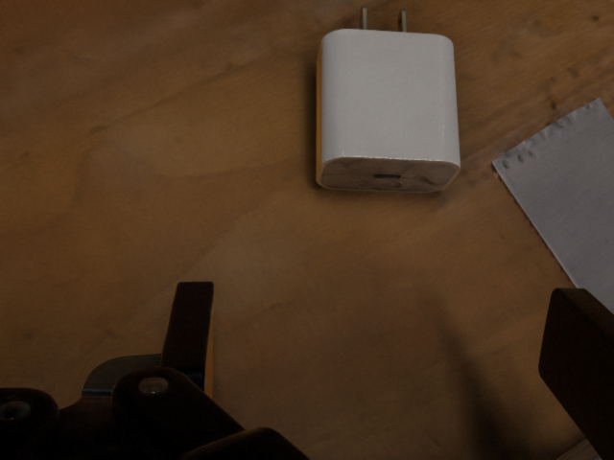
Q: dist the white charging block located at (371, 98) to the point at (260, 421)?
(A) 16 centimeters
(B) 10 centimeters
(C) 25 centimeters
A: B
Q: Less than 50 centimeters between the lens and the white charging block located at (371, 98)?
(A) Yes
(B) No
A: A
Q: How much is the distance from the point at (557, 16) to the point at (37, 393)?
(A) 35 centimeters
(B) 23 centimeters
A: B
